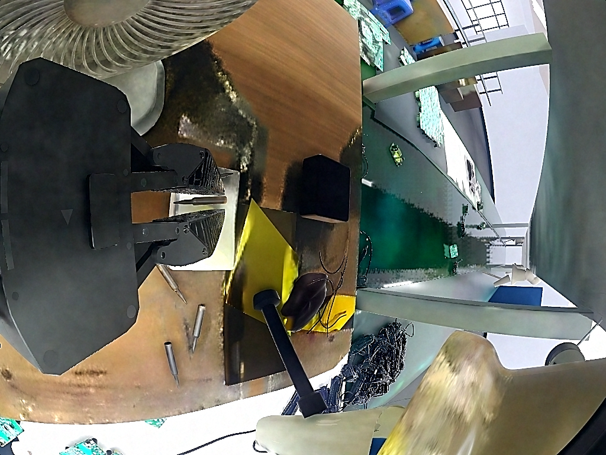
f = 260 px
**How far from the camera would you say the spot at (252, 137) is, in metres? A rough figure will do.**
0.25 m

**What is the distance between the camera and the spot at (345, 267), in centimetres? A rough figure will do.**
35 cm

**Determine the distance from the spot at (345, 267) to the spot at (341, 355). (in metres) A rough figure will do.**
0.13 m

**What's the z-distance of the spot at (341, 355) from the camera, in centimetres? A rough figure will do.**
34 cm

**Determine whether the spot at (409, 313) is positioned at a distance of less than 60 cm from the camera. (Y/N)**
Y

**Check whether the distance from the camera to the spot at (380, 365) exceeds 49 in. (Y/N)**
N

